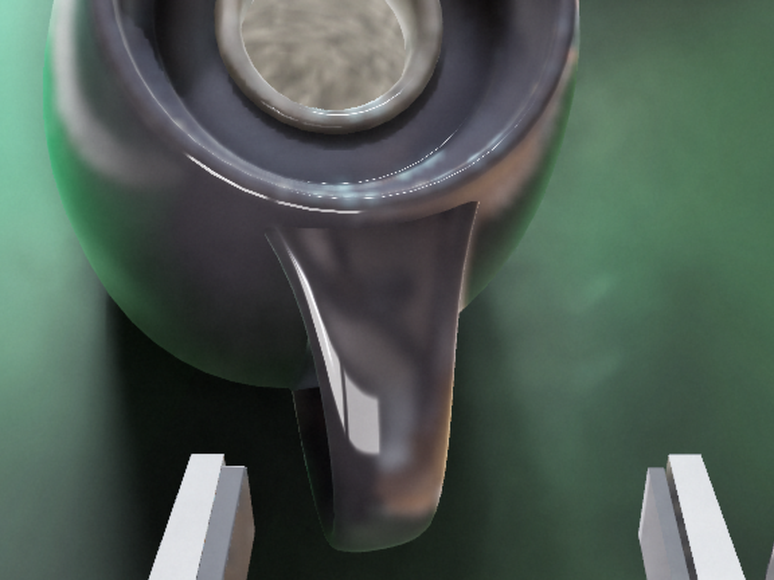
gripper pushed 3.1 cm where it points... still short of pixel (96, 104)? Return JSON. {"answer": true}
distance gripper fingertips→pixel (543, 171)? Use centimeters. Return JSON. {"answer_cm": 8}
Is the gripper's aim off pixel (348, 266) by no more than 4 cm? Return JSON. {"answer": true}
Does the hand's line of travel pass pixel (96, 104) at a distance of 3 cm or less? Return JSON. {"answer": false}
